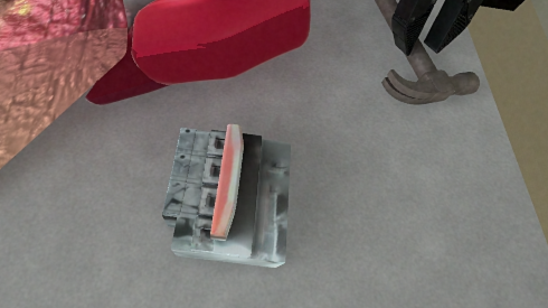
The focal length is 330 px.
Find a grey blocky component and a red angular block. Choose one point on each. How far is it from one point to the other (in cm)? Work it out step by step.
Grey blocky component: at (225, 205), depth ≈ 22.8 cm
Red angular block: at (200, 19), depth ≈ 32.9 cm
Gap in the image plane ≈ 16.8 cm
Depth gap = 32.9 − 22.8 = 10.1 cm
Distance = √(gap in the image plane² + depth gap²) = √(16.8² + 10.1²) = 19.6 cm
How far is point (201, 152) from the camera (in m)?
0.280
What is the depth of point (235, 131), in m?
0.258
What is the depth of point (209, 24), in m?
0.325
